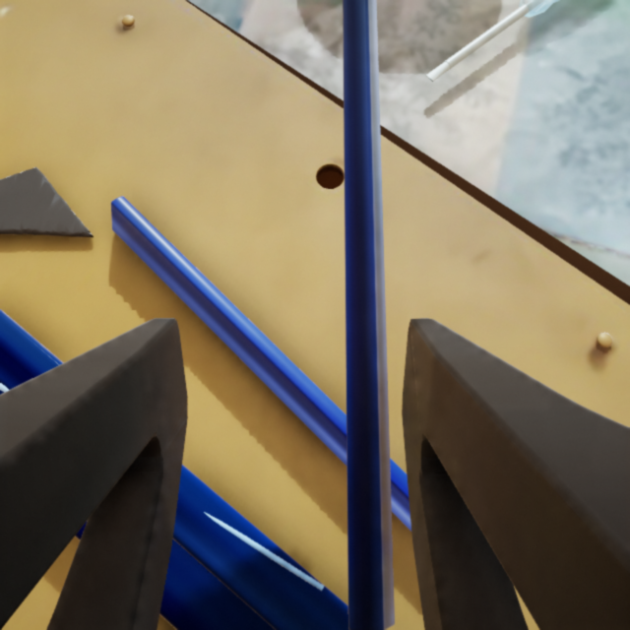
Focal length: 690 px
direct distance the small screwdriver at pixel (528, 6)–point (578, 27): 2 centimeters.
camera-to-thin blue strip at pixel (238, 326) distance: 17 centimeters.
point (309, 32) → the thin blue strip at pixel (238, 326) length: 13 centimeters.
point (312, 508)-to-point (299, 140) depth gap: 3 centimeters.
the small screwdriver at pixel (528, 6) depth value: 24 centimeters.
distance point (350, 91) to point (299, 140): 10 centimeters.
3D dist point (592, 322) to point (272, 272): 9 centimeters.
